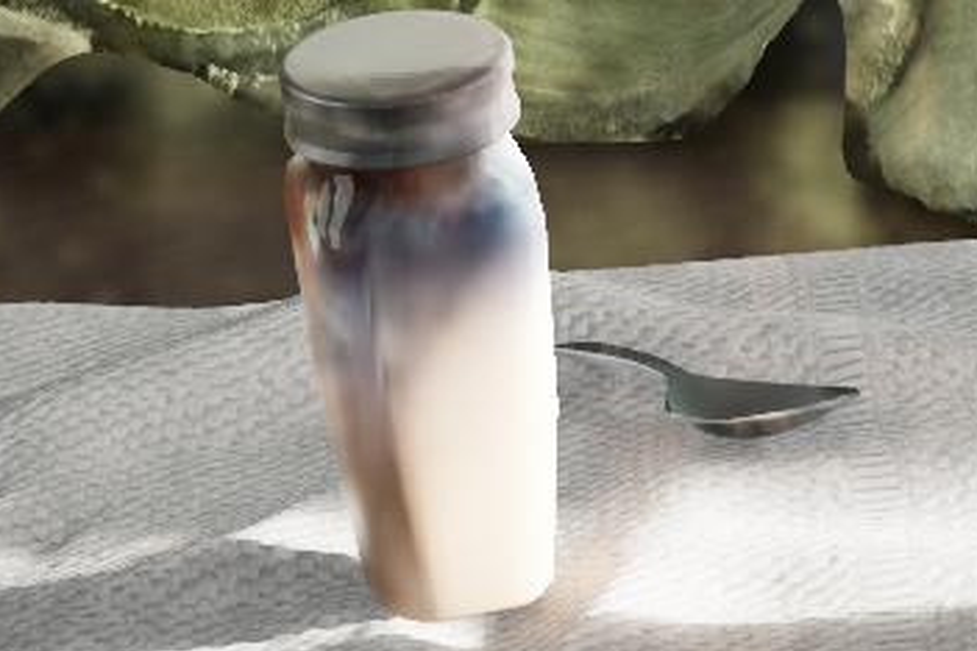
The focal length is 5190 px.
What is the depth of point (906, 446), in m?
1.012
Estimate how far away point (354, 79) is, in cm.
90.7
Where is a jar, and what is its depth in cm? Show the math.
Position in the image: (435, 516)
Edges: (320, 398), (553, 358)
Size in pixels = √((553 - 320)² + (398 - 358)²) = 236 px
Physical size ≈ 4.5 cm
Depth = focal length · physical size / size in pixels = 5190 · 4.5 / 236 = 99.0 cm
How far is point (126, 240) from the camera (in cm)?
119.1
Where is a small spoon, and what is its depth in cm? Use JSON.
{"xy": [719, 407], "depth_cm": 104.1}
